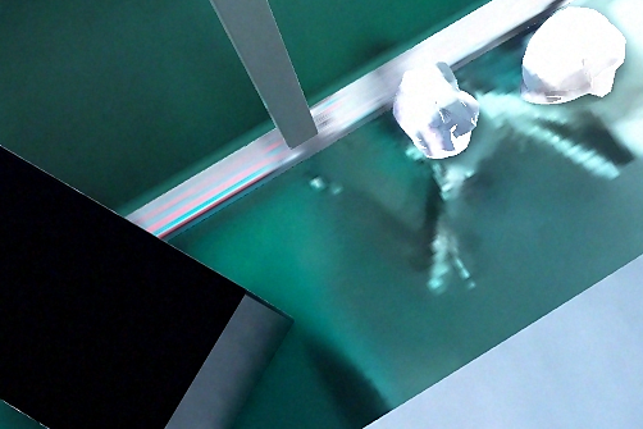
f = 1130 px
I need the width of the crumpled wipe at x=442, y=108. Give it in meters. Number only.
0.08
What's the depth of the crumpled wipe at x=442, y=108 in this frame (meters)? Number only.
1.28
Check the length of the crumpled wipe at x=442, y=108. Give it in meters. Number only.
0.11
